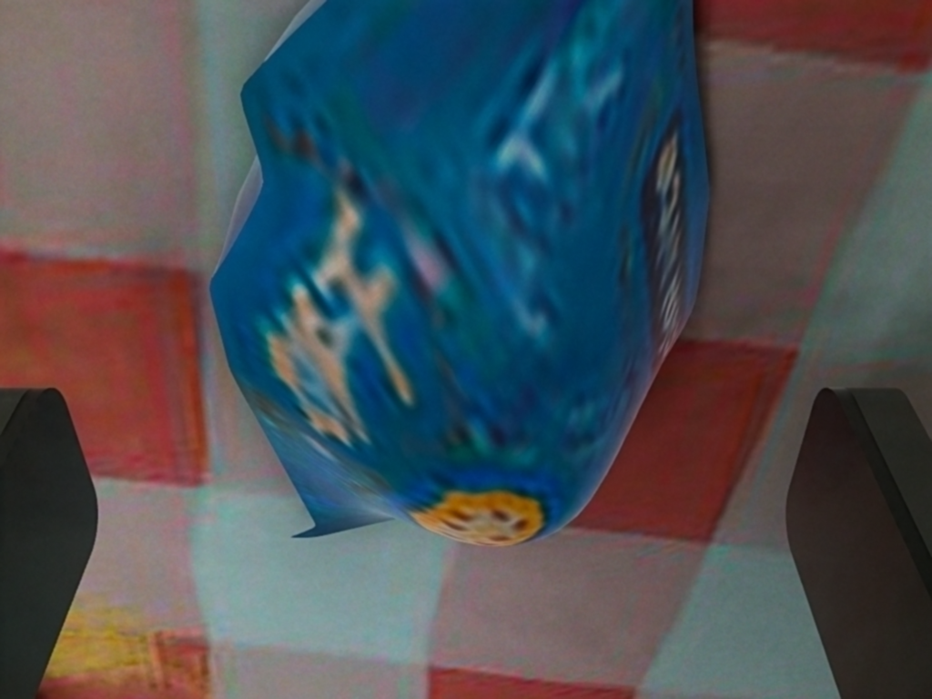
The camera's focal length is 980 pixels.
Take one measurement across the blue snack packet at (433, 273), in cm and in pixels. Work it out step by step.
Actual size ≈ 5.9 cm
Edges: (212, 273), (699, 273)
Size in the image = 699 − 212 = 487 px
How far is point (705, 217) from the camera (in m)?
0.123
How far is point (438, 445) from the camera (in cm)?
10.8
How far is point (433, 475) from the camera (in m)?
0.111
